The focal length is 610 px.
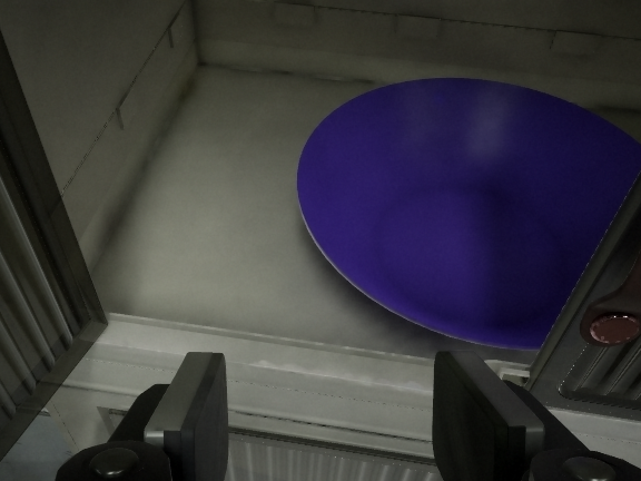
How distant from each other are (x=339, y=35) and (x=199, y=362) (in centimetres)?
39.5

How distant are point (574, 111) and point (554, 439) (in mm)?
331

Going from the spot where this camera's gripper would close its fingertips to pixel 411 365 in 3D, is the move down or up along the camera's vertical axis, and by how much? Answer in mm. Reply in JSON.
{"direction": "down", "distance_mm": 25}

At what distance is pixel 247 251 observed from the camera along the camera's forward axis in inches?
13.95

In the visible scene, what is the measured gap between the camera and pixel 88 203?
329 millimetres

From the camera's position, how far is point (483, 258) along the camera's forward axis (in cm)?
35.1

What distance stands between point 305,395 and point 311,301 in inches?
2.73

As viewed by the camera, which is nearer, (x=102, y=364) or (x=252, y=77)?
(x=102, y=364)

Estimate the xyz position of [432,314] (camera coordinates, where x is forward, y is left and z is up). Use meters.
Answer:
(0.315, -0.057, -0.038)

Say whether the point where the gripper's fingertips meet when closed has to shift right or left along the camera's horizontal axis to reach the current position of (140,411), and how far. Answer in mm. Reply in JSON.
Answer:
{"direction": "left", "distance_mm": 30}

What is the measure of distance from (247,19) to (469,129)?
18.8 centimetres

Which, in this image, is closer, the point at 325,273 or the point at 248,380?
the point at 248,380

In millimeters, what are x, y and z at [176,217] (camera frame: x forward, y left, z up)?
(370, 87, 14)

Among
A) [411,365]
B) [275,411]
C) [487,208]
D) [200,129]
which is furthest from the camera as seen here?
[200,129]

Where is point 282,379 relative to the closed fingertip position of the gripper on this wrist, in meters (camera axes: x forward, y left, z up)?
(0.150, 0.019, -0.031)

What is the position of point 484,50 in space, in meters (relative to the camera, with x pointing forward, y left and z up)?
(0.449, -0.119, 0.138)

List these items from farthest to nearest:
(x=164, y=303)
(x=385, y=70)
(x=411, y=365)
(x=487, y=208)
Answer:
1. (x=385, y=70)
2. (x=487, y=208)
3. (x=164, y=303)
4. (x=411, y=365)

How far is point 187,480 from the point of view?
7.6 centimetres

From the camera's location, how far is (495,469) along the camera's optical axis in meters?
0.078

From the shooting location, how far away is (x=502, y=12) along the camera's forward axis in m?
0.427

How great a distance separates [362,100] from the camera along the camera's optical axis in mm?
371

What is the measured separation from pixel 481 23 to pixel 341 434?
302 millimetres

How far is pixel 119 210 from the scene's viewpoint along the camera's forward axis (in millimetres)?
370

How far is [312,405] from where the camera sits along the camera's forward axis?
27.8 cm

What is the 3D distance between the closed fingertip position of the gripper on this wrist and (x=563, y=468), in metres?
0.052

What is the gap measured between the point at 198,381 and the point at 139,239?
0.915 feet
